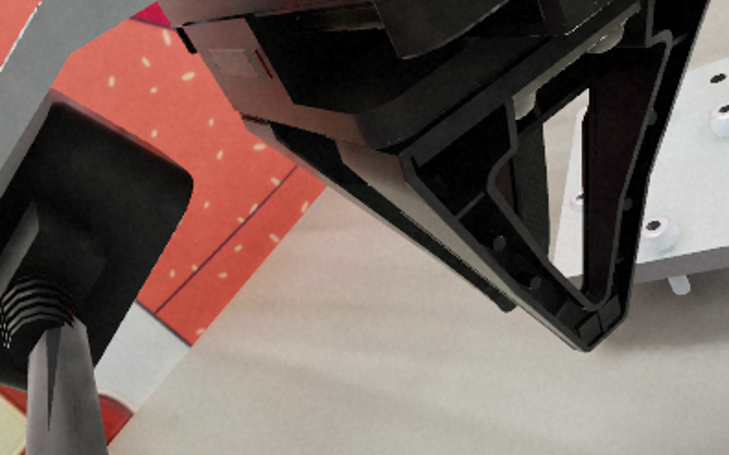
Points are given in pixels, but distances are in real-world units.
* **pixel (183,37)–pixel (597,431) distance:** 0.18 m.
* **shallower of pixel (597,431) and pixel (483,13):** Pixel (483,13).
* **pixel (648,306) observed depth:** 0.25 m.
* **pixel (648,306) to pixel (705,23) dist:** 0.22 m.
* **front-most of pixel (705,23), pixel (183,37):** Pixel (183,37).
* **pixel (369,398) compared to pixel (672,385), nearer:** Pixel (672,385).
